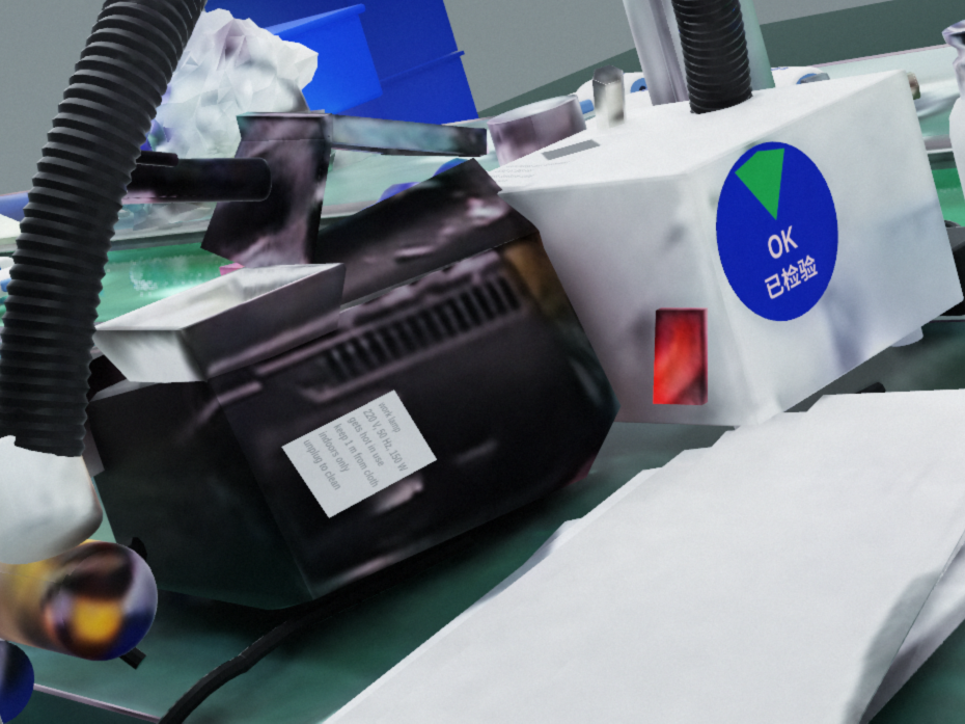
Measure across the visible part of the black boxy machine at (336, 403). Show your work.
True span ≈ 15.9 cm
Opposite edges: (226, 158), (406, 558)
Span in the image = √((406 − 226)² + (558 − 158)²) = 439 px
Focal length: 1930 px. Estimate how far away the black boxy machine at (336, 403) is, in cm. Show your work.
Distance from the camera = focal length × true span ÷ span in the image = 1930 × 15.9 ÷ 439 = 69.9 cm
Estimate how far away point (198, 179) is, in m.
0.688
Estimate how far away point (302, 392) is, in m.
0.662
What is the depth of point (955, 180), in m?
1.168
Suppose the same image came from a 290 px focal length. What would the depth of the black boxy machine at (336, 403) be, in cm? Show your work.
Distance from the camera = focal length × true span ÷ span in the image = 290 × 15.9 ÷ 439 = 10.5 cm
